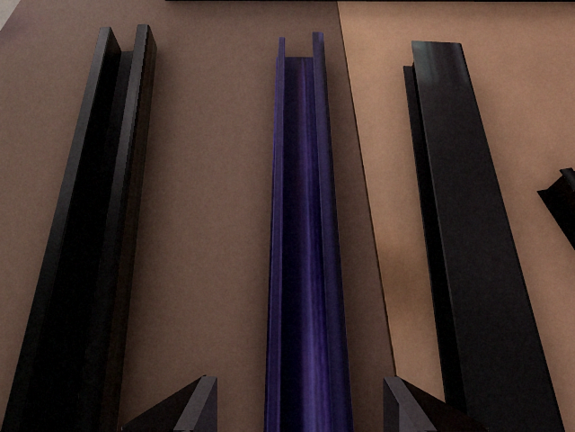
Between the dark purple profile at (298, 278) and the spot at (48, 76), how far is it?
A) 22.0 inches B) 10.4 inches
B) 10.4 inches
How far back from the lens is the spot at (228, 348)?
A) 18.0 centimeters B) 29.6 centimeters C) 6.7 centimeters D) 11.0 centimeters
A) 18.0 centimeters
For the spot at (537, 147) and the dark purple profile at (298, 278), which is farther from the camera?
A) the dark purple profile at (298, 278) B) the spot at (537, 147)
B) the spot at (537, 147)
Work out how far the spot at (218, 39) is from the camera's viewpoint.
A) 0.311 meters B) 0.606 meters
A) 0.311 meters
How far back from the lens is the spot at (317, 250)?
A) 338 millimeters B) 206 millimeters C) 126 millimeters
B) 206 millimeters
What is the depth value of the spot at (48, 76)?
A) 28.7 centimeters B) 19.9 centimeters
A) 28.7 centimeters
